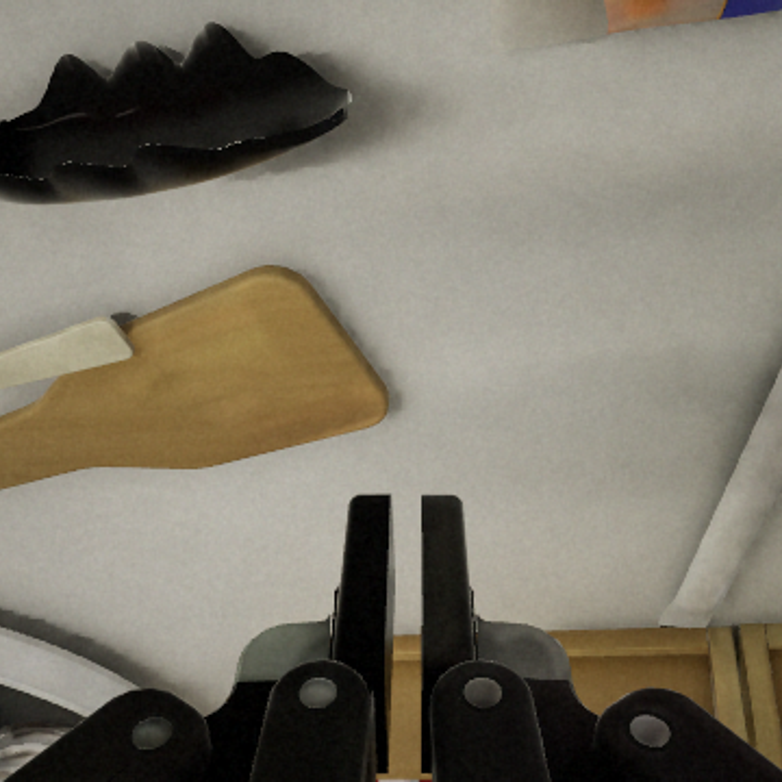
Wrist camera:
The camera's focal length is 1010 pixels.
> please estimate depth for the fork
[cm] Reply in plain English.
The camera depth at the fork is 24.9 cm.
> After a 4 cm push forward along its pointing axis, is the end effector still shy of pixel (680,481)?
Yes.
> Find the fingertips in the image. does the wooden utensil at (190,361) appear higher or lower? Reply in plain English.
In the image, the wooden utensil at (190,361) appears higher than the fingertips.
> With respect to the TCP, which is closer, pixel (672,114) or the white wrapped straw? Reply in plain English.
For pixel (672,114) versus the white wrapped straw, the item nearer the tool tip is pixel (672,114).
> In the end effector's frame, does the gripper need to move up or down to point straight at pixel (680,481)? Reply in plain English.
In gripper coordinates, pointing straight at pixel (680,481) requires the gripper to move down.
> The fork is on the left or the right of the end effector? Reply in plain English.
To grasp the fork, the jaws have to slide left.
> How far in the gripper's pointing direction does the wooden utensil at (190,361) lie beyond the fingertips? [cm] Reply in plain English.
Depth-wise, along the approach, the wooden utensil at (190,361) lies in front of the fingers by 9.8 cm.
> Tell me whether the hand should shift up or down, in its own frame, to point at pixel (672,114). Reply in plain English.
In gripper coordinates, pointing straight at pixel (672,114) requires the gripper to move up.
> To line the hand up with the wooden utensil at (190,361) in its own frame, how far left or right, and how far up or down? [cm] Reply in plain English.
The in-plane displacement from the gripper axis to the wooden utensil at (190,361) amounts to 5.5 cm left and 2.0 cm down.
